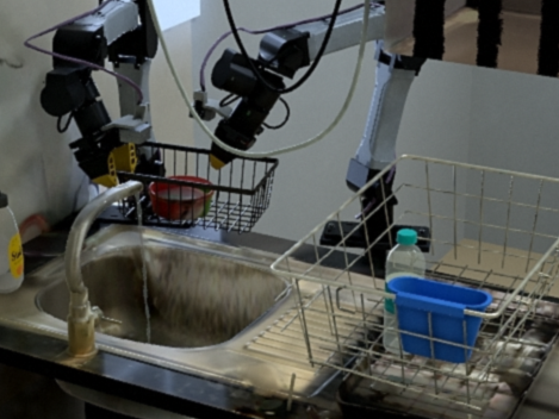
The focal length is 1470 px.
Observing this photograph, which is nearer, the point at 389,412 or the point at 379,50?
the point at 389,412

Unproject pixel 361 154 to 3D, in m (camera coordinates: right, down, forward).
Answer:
(0.154, -0.104, 2.745)

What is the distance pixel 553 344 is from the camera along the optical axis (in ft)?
7.677

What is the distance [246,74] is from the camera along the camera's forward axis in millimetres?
2530

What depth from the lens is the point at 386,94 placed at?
2693 millimetres

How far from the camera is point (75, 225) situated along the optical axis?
2.307 meters

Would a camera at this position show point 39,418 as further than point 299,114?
No

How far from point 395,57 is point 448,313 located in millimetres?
782

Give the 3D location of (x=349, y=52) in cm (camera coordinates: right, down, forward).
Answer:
(18.8, -41.9, 391.3)

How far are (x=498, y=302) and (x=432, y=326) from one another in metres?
0.509

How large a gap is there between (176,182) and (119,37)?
34.8cm

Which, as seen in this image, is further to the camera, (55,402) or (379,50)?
(55,402)

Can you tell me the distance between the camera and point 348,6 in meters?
3.854

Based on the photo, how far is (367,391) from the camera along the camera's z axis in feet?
7.329

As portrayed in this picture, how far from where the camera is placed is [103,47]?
2458 mm

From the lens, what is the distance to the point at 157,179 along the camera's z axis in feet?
8.230

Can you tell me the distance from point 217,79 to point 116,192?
305 mm
